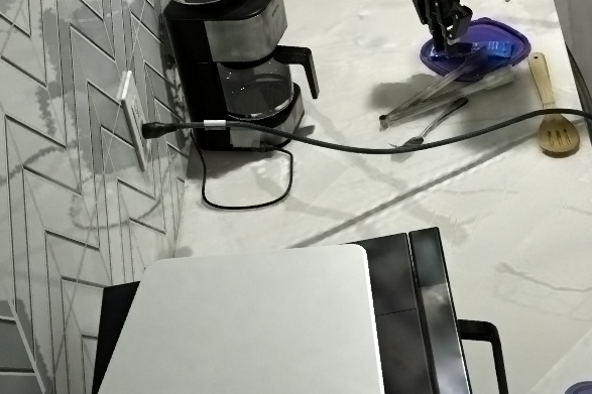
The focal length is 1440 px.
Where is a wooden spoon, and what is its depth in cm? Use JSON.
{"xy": [548, 123], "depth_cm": 225.4}
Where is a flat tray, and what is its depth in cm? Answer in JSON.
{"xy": [311, 370], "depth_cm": 134.7}
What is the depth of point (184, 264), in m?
1.514
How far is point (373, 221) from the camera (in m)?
2.121
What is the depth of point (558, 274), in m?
1.959
